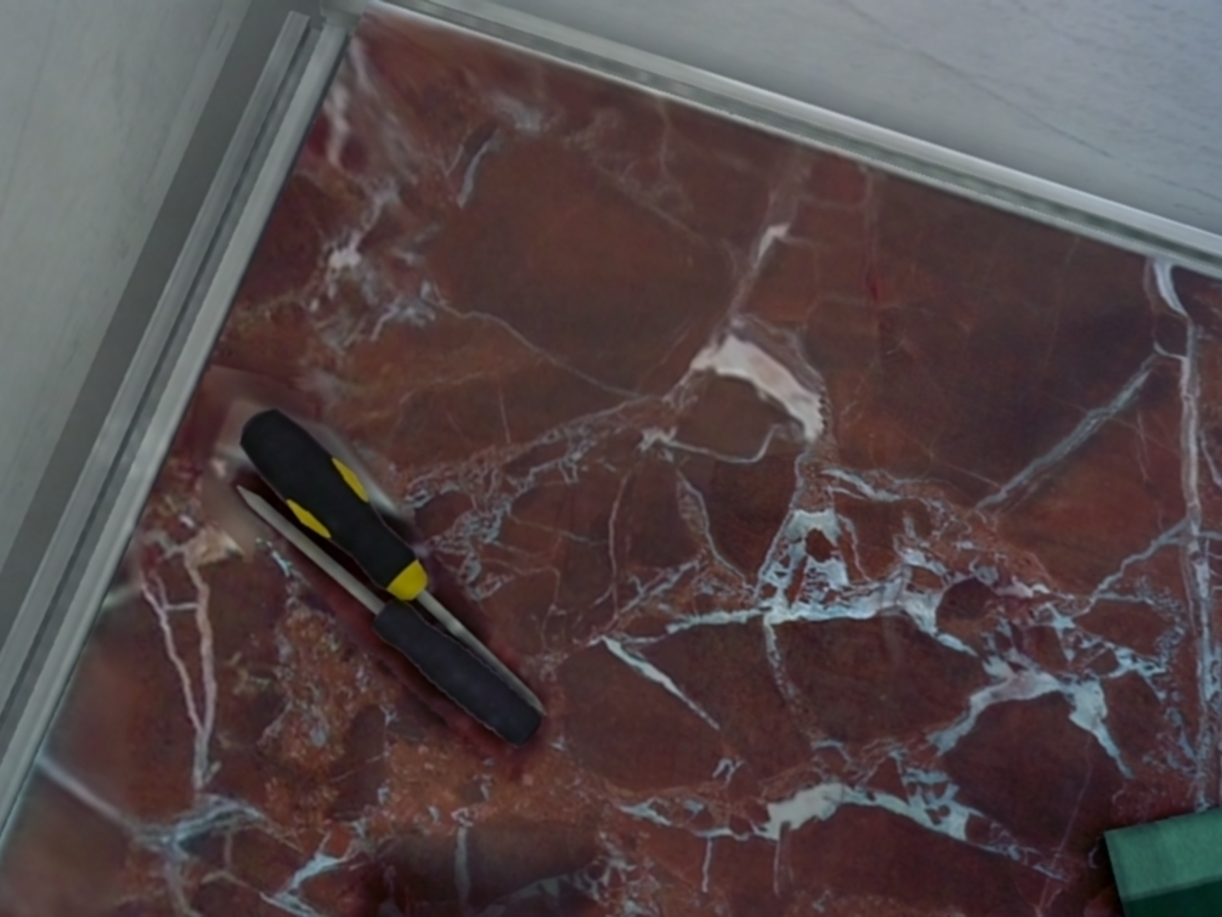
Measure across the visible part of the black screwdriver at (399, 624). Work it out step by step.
Actual span ≈ 15.7 cm
Endpoints: (237, 489), (532, 734)
Apparent span = √((532 - 237)² + (734 - 489)²) = 383 px
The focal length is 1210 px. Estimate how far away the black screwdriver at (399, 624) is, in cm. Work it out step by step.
Depth = focal length · actual span / apparent span = 1210 · 15.7 / 383 = 49.6 cm
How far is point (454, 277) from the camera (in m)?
0.545
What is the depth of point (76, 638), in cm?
50.1
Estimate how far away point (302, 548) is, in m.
0.496
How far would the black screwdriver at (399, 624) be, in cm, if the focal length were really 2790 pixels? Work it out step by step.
Depth = focal length · actual span / apparent span = 2790 · 15.7 / 383 = 114.4 cm
